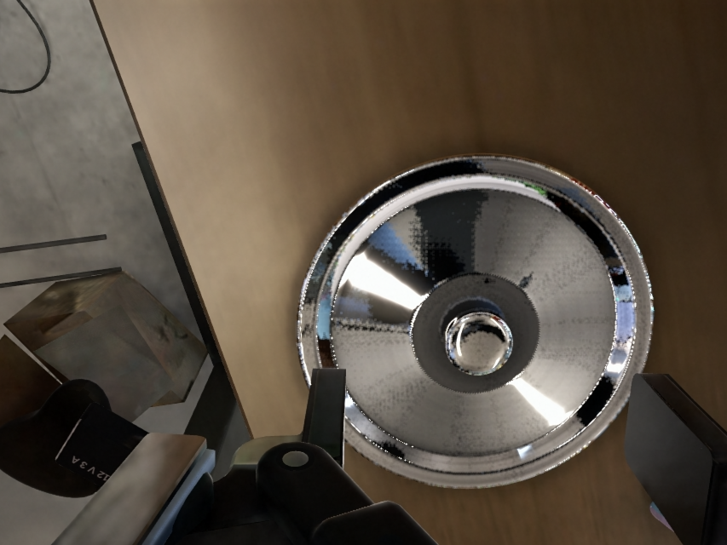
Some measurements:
Operator: I'm trying to aim at the silver pot lid @ 520,292 — tell me the sideways and up/down shift.
Robot: 1.5 centimeters right, 1.5 centimeters up.
Operator: I'm trying to aim at pixel 357,426 — tell me the sideways and up/down shift.
Robot: 2.9 centimeters left, 2.6 centimeters down.
Operator: I'm trying to aim at pixel 602,40 — tell me the sideways and up/down shift.
Robot: 3.3 centimeters right, 8.0 centimeters up.
Operator: The silver pot lid @ 520,292: how far in front of the fingers, along the direction the hand points?
Robot: 3.4 centimeters.
Operator: How far forward along the tool axis does pixel 602,40 sit relative to the gripper's fingertips?
Robot: 3.8 centimeters.
